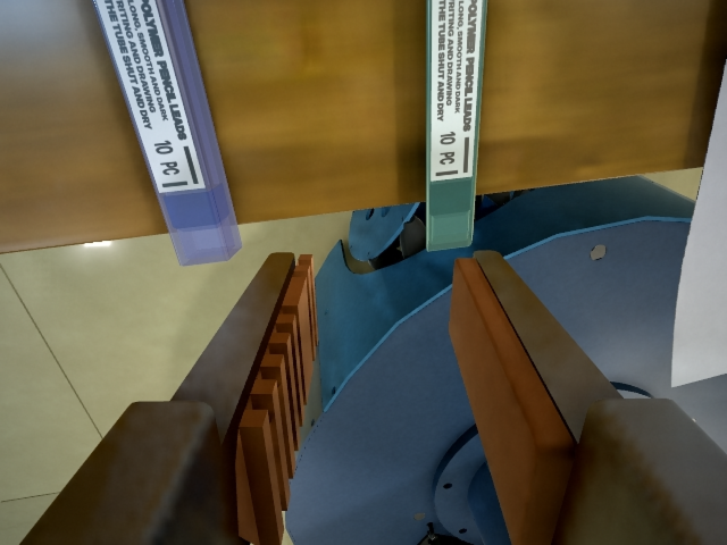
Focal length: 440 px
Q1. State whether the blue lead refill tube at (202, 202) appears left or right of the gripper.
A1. left

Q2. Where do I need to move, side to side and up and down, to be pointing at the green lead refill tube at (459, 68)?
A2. 1.1 cm right, 3.4 cm up

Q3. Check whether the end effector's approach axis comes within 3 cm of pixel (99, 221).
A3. no

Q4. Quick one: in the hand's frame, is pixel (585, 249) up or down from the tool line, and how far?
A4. 8.6 cm down

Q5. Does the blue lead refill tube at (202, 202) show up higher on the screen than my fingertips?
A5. yes

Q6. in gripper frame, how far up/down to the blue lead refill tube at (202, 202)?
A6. 1.4 cm up

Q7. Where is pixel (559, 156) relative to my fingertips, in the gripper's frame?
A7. 3.3 cm right, 1.9 cm up, 2.0 cm forward

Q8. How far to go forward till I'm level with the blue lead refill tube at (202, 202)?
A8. 0.6 cm

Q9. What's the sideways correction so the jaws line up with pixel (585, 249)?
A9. 15.3 cm right

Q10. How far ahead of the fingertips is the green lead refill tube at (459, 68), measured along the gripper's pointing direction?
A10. 1.0 cm

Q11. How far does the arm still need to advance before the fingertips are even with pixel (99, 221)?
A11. 0.9 cm

